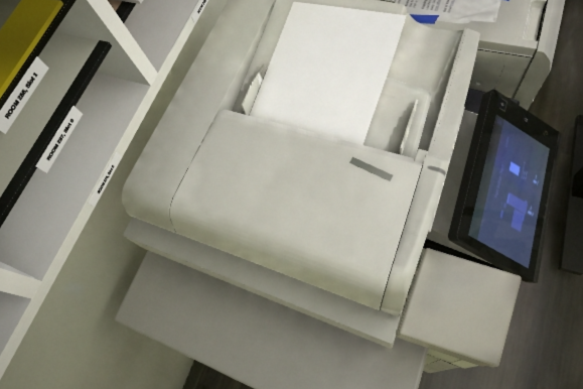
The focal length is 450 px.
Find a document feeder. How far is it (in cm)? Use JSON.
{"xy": [301, 204], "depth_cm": 66.8}
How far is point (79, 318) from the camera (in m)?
0.979
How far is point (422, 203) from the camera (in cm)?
63.8
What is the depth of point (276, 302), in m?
0.852
